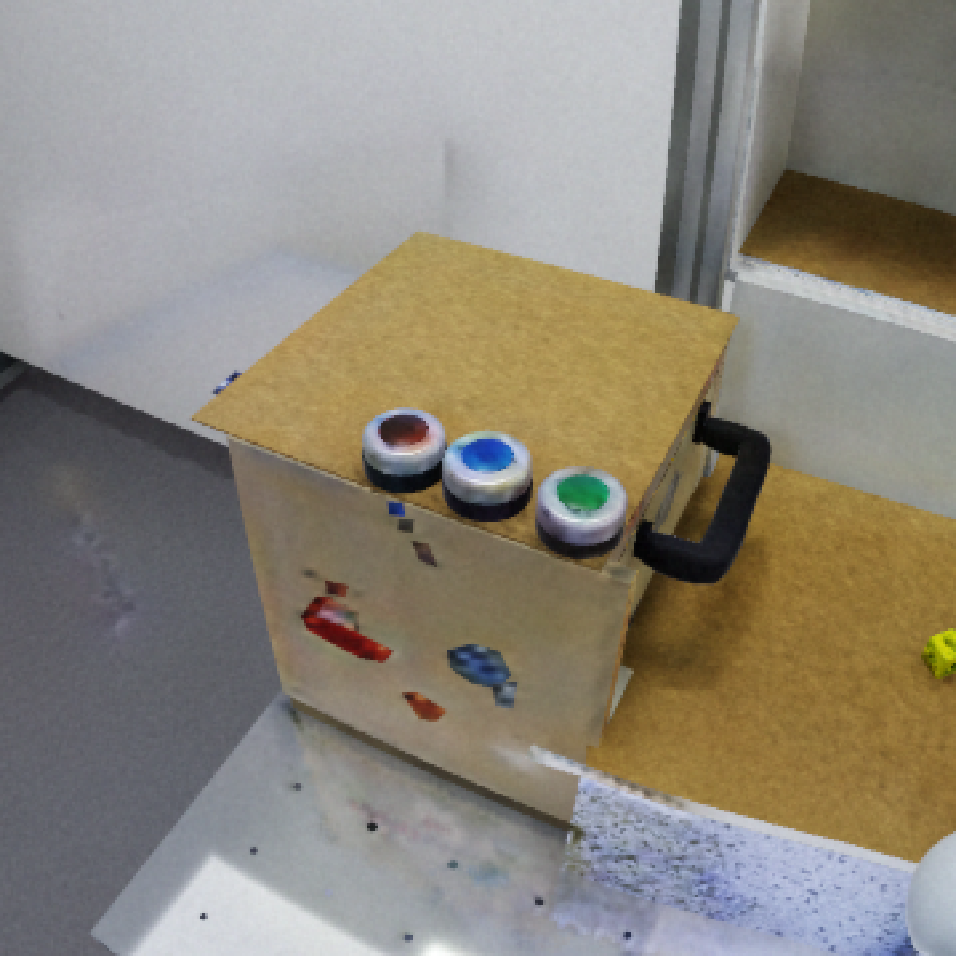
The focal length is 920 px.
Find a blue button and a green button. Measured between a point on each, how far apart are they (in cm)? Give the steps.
Blue button: at (475, 485), depth ≈ 69.7 cm
Green button: at (603, 525), depth ≈ 66.4 cm
Offset in the image plane ≈ 9.7 cm
Depth offset = 69.7 − 66.4 = 3.3 cm
Total distance = √(offset in the image plane² + depth offset²) = √(9.7² + 3.3²) = 10.2 cm
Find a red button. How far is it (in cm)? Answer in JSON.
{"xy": [422, 459], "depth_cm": 72.9}
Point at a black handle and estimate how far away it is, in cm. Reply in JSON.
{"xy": [661, 544], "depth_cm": 76.6}
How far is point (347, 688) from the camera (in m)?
0.956
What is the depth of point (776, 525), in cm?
102.0
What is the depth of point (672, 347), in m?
0.906
